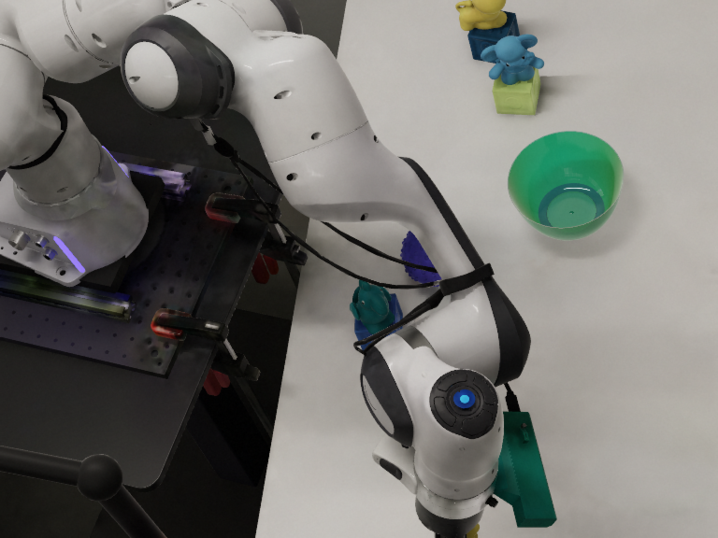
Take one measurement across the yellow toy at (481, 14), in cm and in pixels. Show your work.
True span: about 6.6 cm
Edge pixels: (459, 15), (505, 13)
Span in pixels = sqrt((505 - 459)^2 + (15 - 13)^2) = 46 px
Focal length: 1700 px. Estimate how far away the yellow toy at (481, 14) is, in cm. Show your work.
Distance from the camera = focal length * true span / span in pixels = 1700 * 6.6 / 46 = 243.9 cm
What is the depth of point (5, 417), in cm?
215.9
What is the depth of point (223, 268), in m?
2.206
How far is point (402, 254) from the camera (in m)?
2.215
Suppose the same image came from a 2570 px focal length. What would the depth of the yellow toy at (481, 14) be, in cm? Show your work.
Distance from the camera = focal length * true span / span in pixels = 2570 * 6.6 / 46 = 368.7 cm
